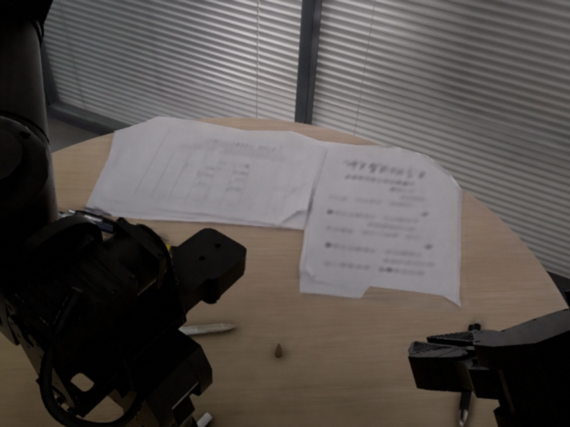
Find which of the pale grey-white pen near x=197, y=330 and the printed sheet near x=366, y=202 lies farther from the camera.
The printed sheet is deeper.
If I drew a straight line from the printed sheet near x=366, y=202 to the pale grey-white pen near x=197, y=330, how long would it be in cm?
About 32.0 cm, straight-line.
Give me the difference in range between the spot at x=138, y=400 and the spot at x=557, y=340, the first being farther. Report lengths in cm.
It's 9.2 cm deeper.
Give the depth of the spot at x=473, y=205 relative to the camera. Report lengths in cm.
Close to 82.9 cm.
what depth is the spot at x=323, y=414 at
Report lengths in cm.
Depth: 58.0 cm.
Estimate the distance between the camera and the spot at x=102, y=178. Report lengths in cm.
84.2 cm, roughly.
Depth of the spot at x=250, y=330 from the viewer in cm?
Roughly 65.3 cm.
